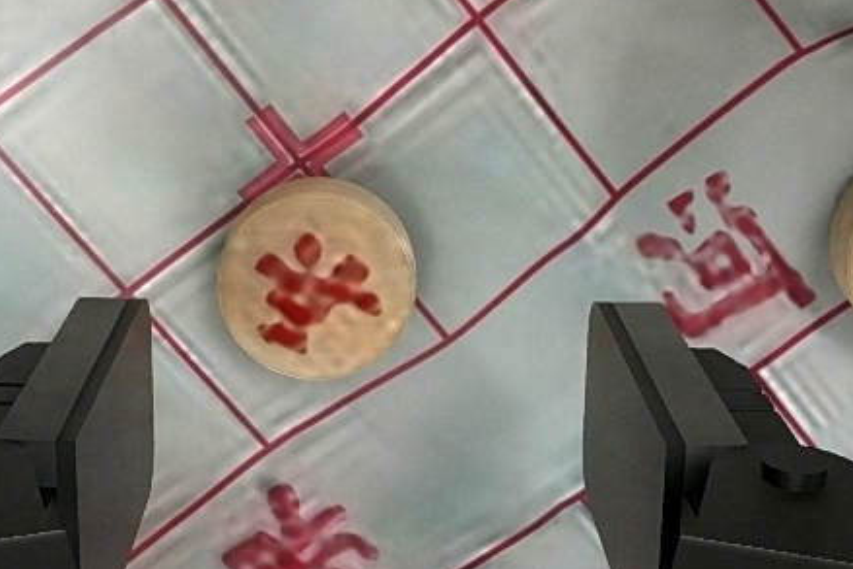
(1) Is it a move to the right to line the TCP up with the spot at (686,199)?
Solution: yes
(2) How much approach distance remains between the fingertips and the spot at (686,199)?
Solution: Something like 4.3 centimetres.
